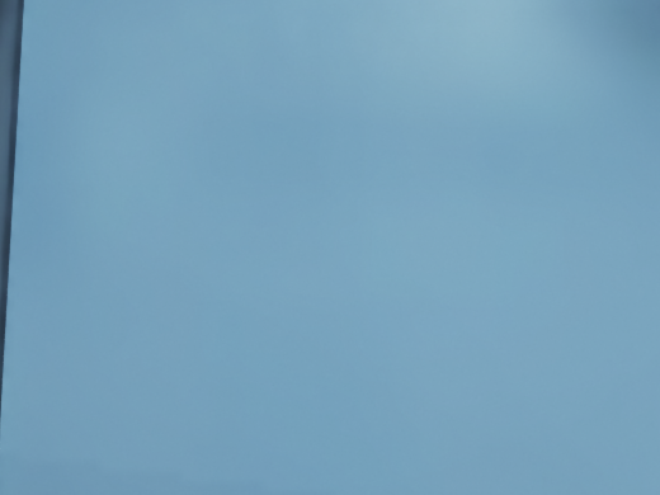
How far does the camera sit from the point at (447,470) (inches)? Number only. 4.3
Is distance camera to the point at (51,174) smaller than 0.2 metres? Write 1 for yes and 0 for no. 1
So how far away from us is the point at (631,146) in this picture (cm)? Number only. 11.5
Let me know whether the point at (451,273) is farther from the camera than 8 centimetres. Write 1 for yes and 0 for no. 1
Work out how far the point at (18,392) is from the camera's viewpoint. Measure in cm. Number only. 11.1
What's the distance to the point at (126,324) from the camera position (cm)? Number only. 11.2
